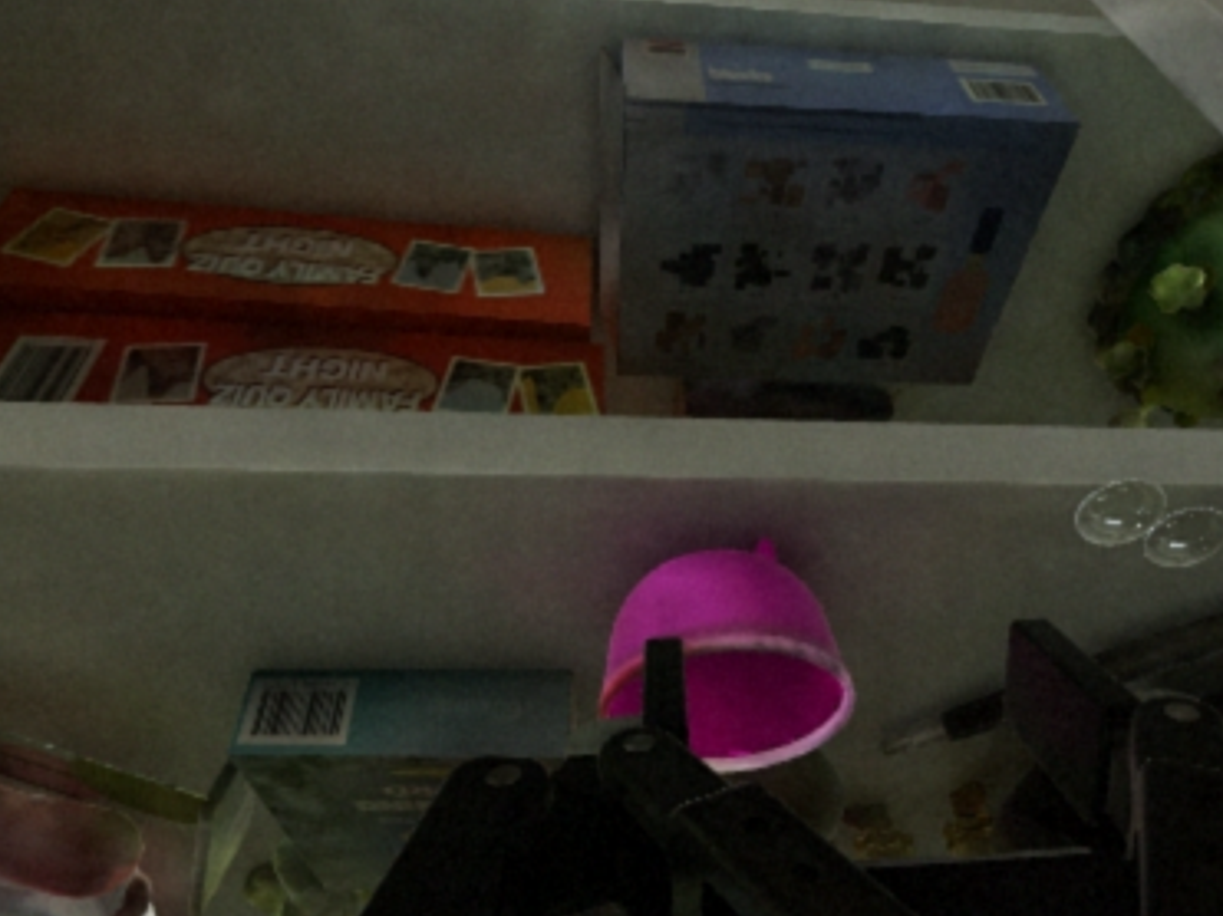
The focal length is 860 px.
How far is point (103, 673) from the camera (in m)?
0.233
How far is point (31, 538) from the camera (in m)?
0.190
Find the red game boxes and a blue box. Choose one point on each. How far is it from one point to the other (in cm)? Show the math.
Red game boxes: pixel (44, 252), depth ~ 38.3 cm
Blue box: pixel (736, 248), depth ~ 39.2 cm
Offset across the image ~ 30.8 cm
Depth offset = 39.2 - 38.3 = 0.9 cm
Total distance = sqrt(offset across the image**2 + depth offset**2) = sqrt(30.8**2 + 0.9**2) = 30.8 cm
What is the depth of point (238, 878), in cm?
35.3
